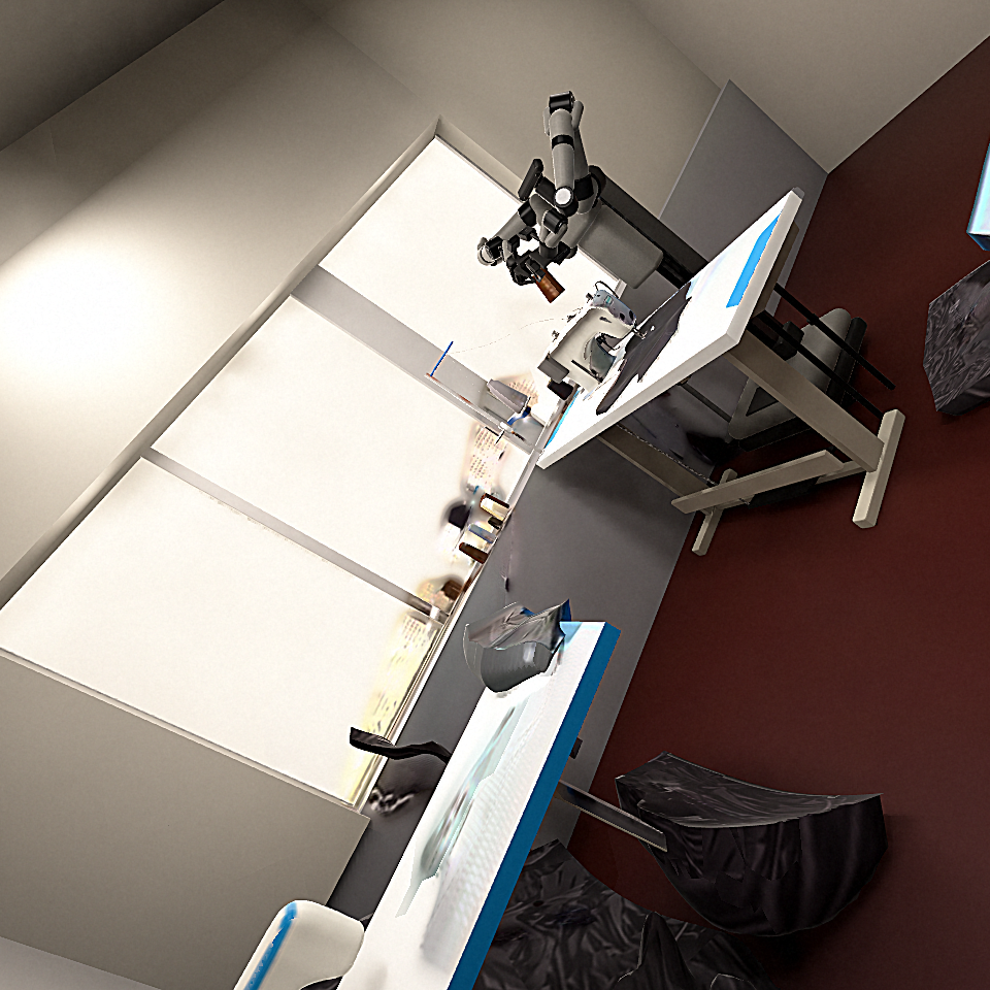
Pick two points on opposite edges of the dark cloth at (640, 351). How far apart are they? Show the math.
Real size ≈ 48.5 cm
Edges: (596, 411), (690, 285)
Size in pixels = √((690 − 596)² + (411 − 285)²) = 157 px
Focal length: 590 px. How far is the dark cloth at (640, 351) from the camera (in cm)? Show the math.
Distance = focal length × real size / size in pixels = 590 × 48.5 / 157 = 182.3 cm
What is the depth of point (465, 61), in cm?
281.7
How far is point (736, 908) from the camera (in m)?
1.114
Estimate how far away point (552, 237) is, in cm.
170.2
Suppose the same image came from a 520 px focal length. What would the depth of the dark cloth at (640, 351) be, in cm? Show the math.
Distance = focal length × real size / size in pixels = 520 × 48.5 / 157 = 160.6 cm
